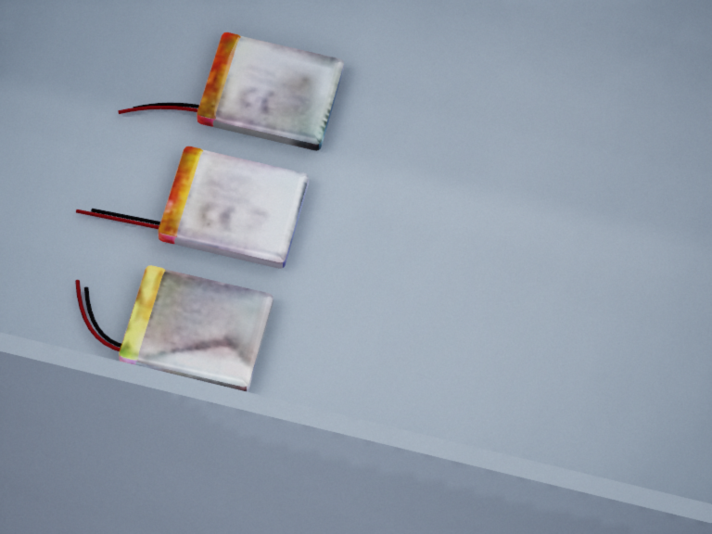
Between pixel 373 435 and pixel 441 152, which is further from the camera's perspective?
pixel 441 152

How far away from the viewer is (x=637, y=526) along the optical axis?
419mm

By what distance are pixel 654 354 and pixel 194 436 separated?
168 mm

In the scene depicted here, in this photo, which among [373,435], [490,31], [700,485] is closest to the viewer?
[373,435]

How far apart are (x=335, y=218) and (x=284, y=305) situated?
2.3 centimetres

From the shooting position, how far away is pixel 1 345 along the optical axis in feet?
1.380

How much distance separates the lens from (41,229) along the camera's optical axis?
583mm

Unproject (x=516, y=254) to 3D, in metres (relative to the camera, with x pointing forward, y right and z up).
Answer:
(0.584, 0.034, 0.003)

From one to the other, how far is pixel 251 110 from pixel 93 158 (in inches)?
1.37

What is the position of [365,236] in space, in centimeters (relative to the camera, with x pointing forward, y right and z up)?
(58.5, 0.2, 0.6)

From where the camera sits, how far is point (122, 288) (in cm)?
57.7

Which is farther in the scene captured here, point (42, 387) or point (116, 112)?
point (116, 112)

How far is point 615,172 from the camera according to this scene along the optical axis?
59.3 centimetres

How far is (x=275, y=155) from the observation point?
593 millimetres

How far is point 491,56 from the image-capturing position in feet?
1.987

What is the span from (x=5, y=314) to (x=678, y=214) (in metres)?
0.142

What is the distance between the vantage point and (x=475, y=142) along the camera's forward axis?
0.596 metres
